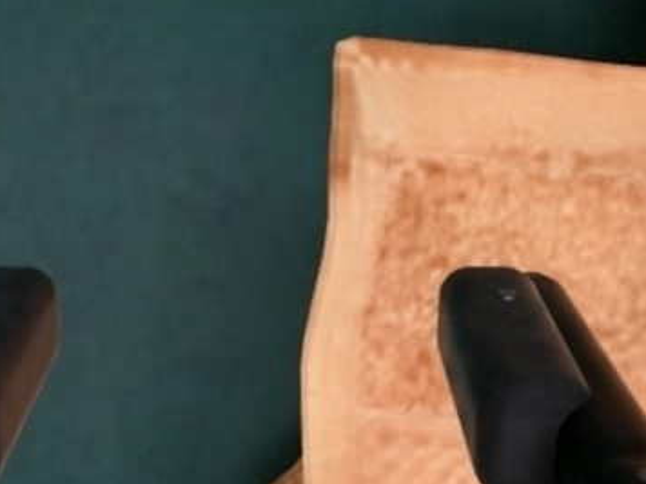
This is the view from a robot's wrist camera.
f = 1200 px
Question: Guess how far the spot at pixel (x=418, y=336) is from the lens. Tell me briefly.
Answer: Close to 19.0 cm.

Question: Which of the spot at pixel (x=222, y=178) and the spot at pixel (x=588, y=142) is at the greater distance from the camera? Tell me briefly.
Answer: The more distant is the spot at pixel (x=222, y=178).

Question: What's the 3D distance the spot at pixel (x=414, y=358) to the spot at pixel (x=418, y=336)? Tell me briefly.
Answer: About 0.3 cm, straight-line.

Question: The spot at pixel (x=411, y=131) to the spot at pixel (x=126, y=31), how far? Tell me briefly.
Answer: roughly 7.3 cm

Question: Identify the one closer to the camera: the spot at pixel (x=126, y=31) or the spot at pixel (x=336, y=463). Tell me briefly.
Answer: The spot at pixel (x=336, y=463) is in front.

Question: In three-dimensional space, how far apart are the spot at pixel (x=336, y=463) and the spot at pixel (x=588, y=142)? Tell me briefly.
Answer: approx 6.4 cm

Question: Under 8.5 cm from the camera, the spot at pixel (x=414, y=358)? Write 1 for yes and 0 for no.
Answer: 0

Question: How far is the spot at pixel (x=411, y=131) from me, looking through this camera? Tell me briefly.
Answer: The spot at pixel (x=411, y=131) sits about 18.1 cm away.

